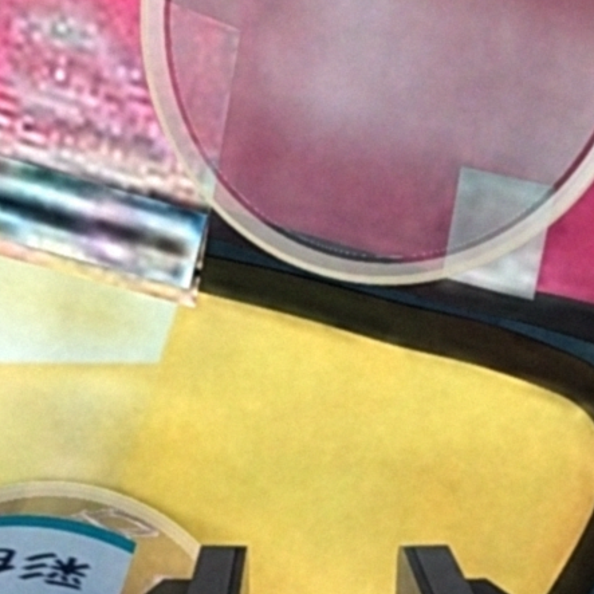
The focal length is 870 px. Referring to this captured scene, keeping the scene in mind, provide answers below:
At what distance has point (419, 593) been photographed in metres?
0.108

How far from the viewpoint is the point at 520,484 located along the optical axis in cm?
20.7

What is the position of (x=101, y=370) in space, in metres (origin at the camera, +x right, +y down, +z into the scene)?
(-0.045, 0.017, 0.199)

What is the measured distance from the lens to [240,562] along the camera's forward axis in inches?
4.54

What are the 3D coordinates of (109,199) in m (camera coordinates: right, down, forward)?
(-0.040, -0.021, 0.189)

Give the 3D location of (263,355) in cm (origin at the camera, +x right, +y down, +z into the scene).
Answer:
(-0.8, 1.4, 19.8)

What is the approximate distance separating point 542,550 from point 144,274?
0.117 metres

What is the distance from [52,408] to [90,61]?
77 mm

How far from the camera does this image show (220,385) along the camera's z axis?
200mm

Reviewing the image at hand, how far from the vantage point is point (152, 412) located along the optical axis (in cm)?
20.1

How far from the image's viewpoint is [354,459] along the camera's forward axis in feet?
0.671

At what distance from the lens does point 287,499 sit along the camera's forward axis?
20.7cm

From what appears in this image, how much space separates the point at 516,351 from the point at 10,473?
0.122m

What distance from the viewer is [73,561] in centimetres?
16.8

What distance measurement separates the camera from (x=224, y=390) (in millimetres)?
200

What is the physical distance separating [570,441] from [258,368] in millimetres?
76

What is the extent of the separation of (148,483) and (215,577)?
0.322 feet
